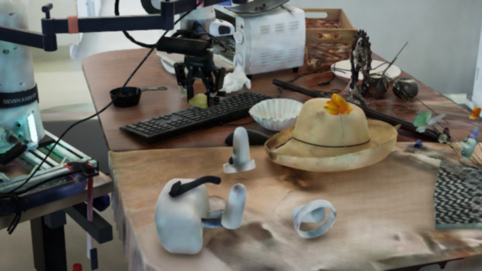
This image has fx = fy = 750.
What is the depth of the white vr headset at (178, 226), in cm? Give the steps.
Real size: about 15.0 cm
Edges: (171, 252), (192, 179)
Size in the image = sqrt((192 - 171)^2 + (252 - 179)^2) = 76 px
Distance = focal length * real size / size in the image = 750 * 15.0 / 76 = 148.0 cm
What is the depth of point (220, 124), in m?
2.025
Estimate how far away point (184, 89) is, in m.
1.910
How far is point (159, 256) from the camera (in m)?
1.403
